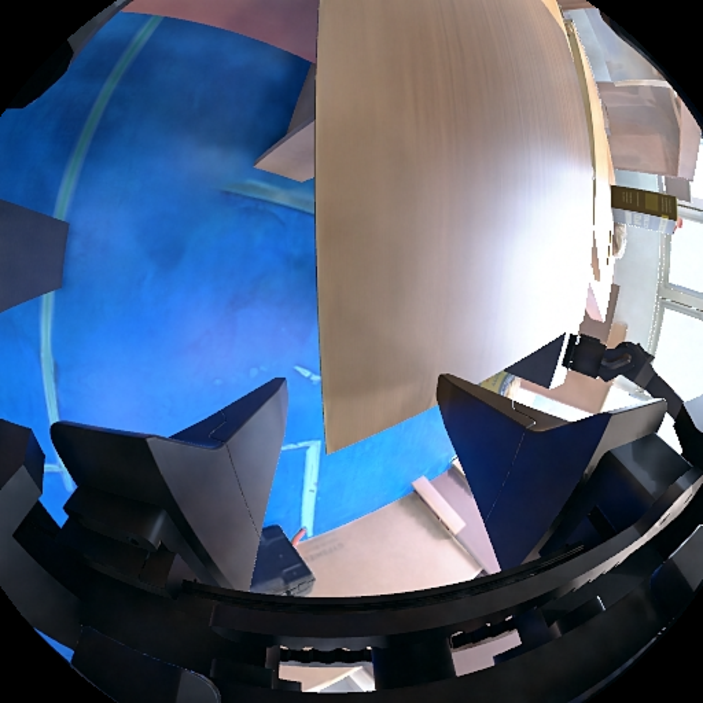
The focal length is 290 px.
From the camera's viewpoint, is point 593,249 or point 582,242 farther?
point 593,249

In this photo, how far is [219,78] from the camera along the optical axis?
1.434 feet

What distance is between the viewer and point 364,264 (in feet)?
0.28

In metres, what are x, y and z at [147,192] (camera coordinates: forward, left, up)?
(0.460, 0.445, 0.346)

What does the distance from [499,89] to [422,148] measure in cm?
8.7

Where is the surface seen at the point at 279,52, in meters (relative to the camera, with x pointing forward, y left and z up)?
(0.482, 0.199, 0.826)

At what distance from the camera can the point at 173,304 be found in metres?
0.58

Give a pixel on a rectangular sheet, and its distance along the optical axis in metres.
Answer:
(451, 257), 0.105 metres

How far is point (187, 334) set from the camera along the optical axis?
2.023 ft

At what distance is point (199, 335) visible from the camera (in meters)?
0.64

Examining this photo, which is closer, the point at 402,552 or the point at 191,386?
the point at 191,386

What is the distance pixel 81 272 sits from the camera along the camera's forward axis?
41.9cm

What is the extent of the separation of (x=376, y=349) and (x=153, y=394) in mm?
710

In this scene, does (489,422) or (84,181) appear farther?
(84,181)

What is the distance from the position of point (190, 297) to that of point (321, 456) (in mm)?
694

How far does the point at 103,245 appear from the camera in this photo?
1.428ft

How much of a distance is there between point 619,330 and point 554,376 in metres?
1.40

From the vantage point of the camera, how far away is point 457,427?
9.0 cm
